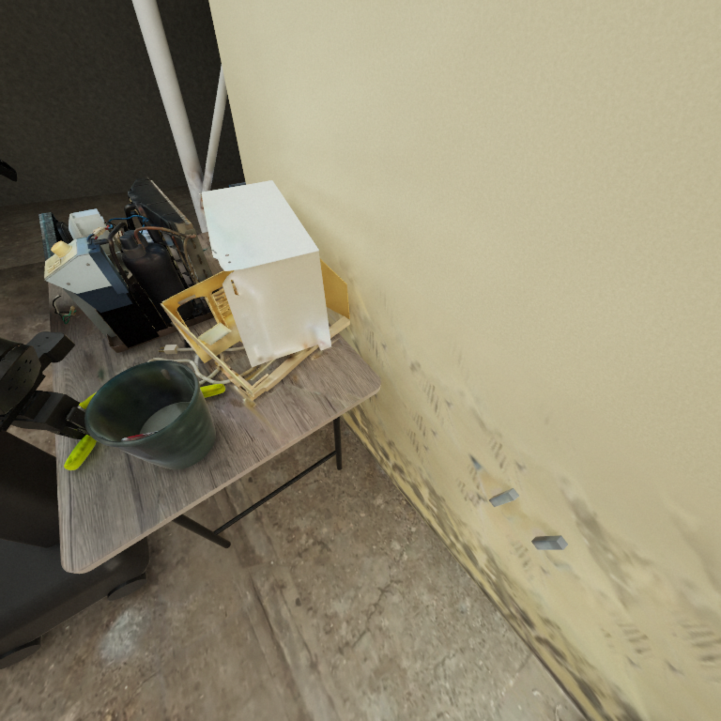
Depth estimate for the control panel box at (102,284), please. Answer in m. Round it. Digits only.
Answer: 0.63
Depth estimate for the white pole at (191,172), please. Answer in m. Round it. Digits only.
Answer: 1.24
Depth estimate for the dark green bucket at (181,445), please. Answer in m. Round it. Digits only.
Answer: 0.51
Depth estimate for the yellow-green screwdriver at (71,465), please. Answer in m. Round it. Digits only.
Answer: 0.55
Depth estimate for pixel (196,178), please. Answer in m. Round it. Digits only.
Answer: 1.26
